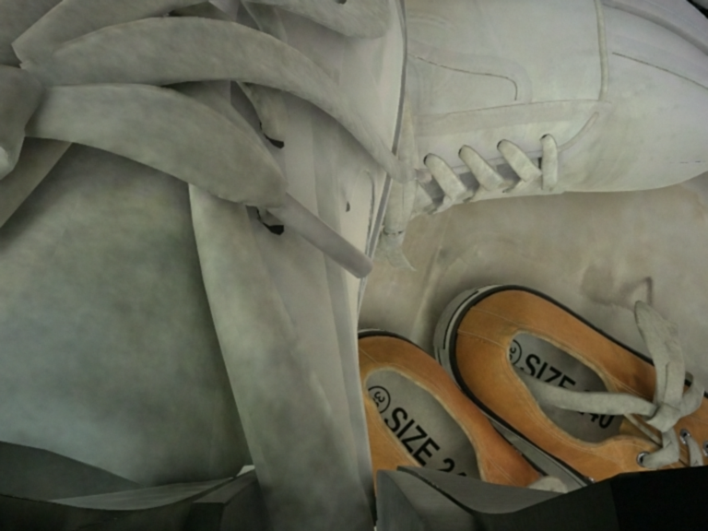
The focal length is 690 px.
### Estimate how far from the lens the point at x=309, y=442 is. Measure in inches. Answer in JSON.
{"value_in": 2.4}

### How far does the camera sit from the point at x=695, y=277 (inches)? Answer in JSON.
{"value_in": 15.4}

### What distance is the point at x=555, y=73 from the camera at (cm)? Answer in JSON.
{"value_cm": 26.4}

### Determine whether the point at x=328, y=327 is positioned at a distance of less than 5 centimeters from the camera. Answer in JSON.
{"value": false}

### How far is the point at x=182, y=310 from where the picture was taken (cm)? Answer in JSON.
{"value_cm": 6.5}

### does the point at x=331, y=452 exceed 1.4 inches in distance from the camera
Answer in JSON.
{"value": true}

